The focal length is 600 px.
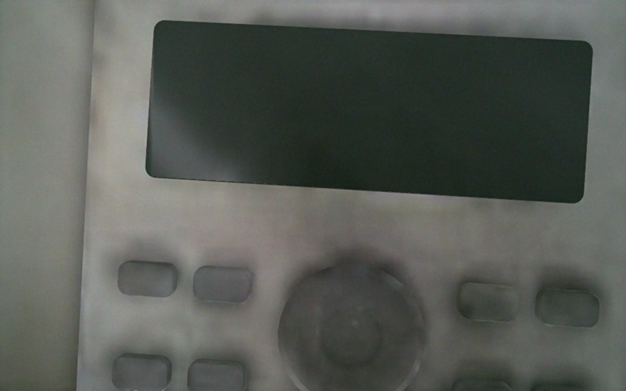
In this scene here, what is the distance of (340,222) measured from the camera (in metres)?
0.083

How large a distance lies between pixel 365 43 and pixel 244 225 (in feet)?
0.098

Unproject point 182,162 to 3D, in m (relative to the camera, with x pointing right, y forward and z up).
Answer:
(-0.018, 0.084, 0.005)

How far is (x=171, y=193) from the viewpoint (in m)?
0.084

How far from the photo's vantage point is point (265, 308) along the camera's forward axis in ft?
0.274

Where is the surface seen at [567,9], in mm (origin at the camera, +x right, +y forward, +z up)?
(34, 81, 25)

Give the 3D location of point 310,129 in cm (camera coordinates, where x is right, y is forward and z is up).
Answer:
(0.0, 8.3, 0.9)

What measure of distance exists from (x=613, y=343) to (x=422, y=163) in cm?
3.5

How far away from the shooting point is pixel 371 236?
0.083 meters

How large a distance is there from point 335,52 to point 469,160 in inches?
0.92

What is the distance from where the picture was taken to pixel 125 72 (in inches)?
3.32

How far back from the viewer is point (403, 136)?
0.082 metres

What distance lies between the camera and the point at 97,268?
0.277 feet

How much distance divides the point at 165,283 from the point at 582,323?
0.183 feet

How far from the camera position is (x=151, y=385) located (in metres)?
0.082

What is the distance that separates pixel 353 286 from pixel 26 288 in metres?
0.055

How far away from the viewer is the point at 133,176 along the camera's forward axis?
0.277 feet
